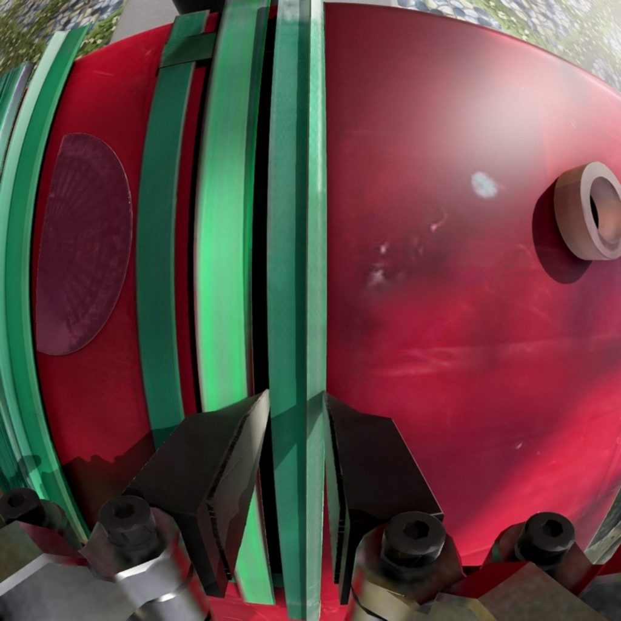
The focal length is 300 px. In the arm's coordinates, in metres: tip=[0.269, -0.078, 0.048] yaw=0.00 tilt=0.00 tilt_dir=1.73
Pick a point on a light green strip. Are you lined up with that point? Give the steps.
Light green strip: pixel (245, 26)
Going straight down, the gripper lands at: (297, 383)
Gap right in the image ≈ -0.022 m
Gap up in the image ≈ 0.138 m
Image right, in the arm's axes = (cos(yaw), sin(yaw)) = (cos(0.00), sin(0.00)) = (1.000, 0.000)
Image up, in the arm's axes = (-sin(yaw), cos(yaw)) = (0.000, 1.000)
Move = gap right · image right + gap up · image up = -0.022 · (1.000, 0.000) + 0.138 · (0.000, 1.000) = (-0.022, 0.138) m
Target = tip + move = (0.269, -0.078) + (-0.022, 0.138) = (0.247, 0.060) m
Distance to move = √((-0.022)² + 0.138²) = 0.140 m
Lined up (within 0.02 m)? 0.140 ≥ 0.02, so no
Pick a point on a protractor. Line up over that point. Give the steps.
Protractor: pixel (100, 205)
Going straight down, the gripper lands at: (297, 383)
Gap right in the image ≈ -0.077 m
Gap up in the image ≈ 0.065 m
Image right, in the arm's axes = (cos(yaw), sin(yaw)) = (cos(0.00), sin(0.00)) = (1.000, 0.000)
Image up, in the arm's axes = (-sin(yaw), cos(yaw)) = (0.000, 1.000)
Move = gap right · image right + gap up · image up = -0.077 · (1.000, 0.000) + 0.065 · (0.000, 1.000) = (-0.077, 0.065) m
Target = tip + move = (0.269, -0.078) + (-0.077, 0.065) = (0.192, -0.013) m
Distance to move = √((-0.077)² + 0.065²) = 0.101 m
Lined up before moving (within 0.02 m)? 0.101 ≥ 0.02, so no
